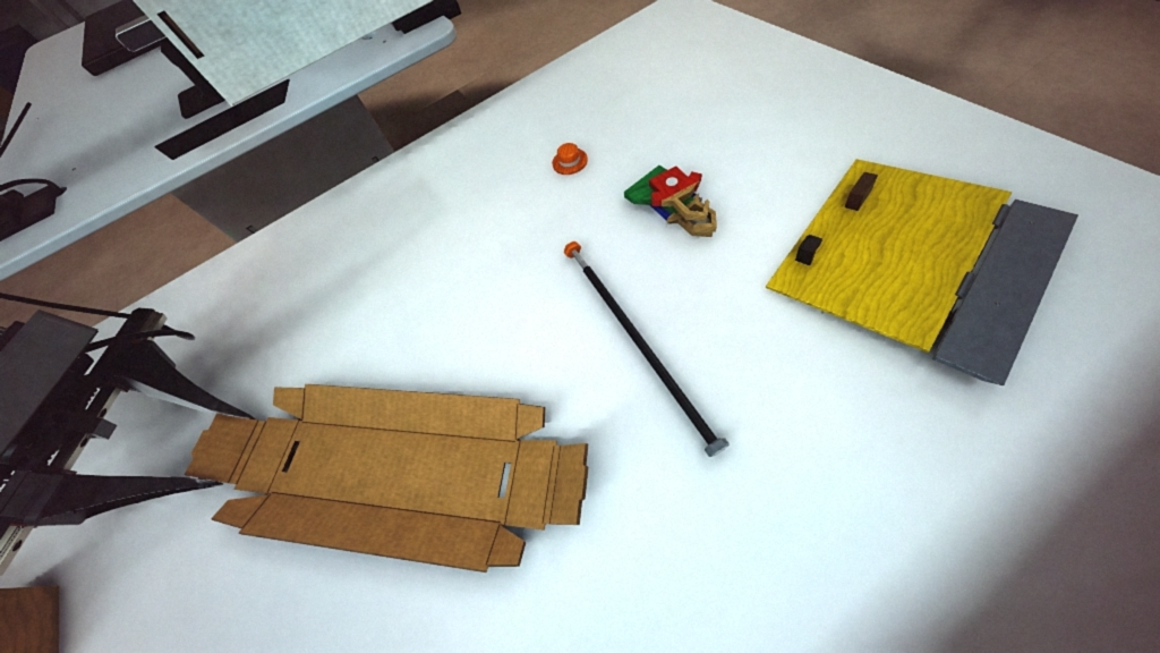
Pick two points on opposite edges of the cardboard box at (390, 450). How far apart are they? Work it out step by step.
Actual size ~ 10.6 cm
Endpoints: (374, 555), (400, 390)
Apparent size = sqrt((400 - 374)**2 + (555 - 390)**2) = 167 px
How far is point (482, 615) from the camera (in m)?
0.241
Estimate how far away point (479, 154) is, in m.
0.449
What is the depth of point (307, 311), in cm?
38.0
